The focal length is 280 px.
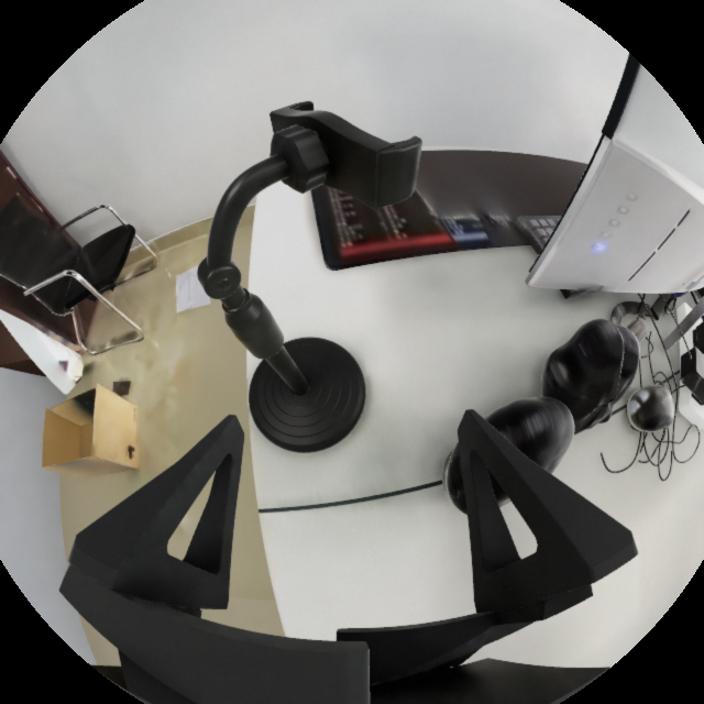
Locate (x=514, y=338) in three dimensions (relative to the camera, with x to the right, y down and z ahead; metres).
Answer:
(0.178, -0.015, 0.274)

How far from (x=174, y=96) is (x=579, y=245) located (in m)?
1.546

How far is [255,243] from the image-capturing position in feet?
1.205

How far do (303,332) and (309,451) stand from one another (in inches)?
4.96

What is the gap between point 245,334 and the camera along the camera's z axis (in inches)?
5.28

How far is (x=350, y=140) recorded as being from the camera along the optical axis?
0.075 metres

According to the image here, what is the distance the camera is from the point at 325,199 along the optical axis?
39.3cm

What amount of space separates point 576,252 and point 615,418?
8.23 inches

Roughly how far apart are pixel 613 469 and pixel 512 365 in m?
0.181

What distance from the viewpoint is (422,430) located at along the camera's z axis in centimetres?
24.4

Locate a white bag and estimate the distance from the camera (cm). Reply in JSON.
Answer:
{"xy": [66, 378], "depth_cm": 94.7}

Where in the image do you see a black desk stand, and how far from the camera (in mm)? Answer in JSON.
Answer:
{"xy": [331, 388], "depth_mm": 243}

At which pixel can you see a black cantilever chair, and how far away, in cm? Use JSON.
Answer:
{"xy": [51, 270], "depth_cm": 84.5}

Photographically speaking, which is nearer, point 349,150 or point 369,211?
point 349,150

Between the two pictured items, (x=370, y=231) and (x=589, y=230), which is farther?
(x=370, y=231)

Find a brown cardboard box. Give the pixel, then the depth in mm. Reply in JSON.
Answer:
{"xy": [98, 442], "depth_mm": 766}

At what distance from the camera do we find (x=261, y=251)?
1.176 feet

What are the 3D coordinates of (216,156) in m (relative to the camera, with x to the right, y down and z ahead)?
(-0.689, -0.990, 1.070)

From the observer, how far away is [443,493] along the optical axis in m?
0.217

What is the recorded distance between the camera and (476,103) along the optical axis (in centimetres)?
92.8

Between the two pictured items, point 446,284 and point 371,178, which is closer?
point 371,178
